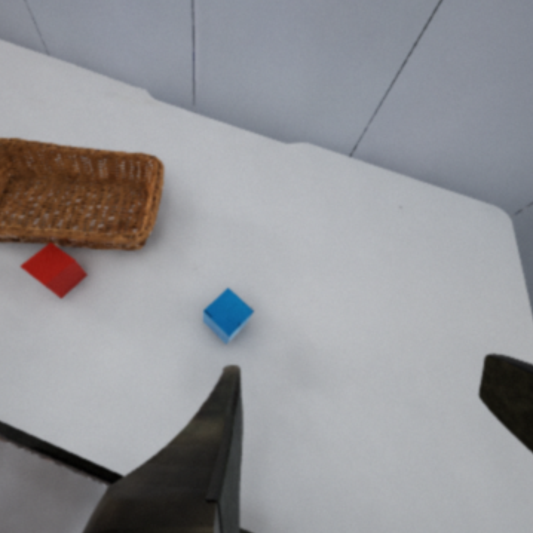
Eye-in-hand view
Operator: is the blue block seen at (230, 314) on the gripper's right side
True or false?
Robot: false
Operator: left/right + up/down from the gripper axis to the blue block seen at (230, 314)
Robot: Aligning the claw with the blue block seen at (230, 314) in the end effector's frame takes 6.9 centimetres to the left and 7.0 centimetres down.
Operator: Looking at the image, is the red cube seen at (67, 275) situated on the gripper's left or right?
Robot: Measured against the claw, the red cube seen at (67, 275) lies left.
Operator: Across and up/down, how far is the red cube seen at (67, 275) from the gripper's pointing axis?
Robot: The sideways and vertical offset from the gripper's axis to the red cube seen at (67, 275) is 30.3 centimetres to the left and 2.2 centimetres down.
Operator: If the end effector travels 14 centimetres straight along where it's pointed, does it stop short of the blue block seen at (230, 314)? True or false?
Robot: true
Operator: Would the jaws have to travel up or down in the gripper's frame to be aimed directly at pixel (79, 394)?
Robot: For pointing at pixel (79, 394), the required vertical shift in gripper coordinates is down.
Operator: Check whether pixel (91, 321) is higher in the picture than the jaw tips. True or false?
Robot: True.
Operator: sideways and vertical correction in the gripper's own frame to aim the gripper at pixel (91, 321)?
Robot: In the gripper's own frame, pointing the fingers straight at pixel (91, 321) calls for a shift of 27.2 centimetres to the left and 8.9 centimetres down.
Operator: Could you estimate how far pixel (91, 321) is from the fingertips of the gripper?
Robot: Measured at the fingertips, my distance to pixel (91, 321) is 37.9 centimetres.
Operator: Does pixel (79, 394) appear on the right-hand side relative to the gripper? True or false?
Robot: false
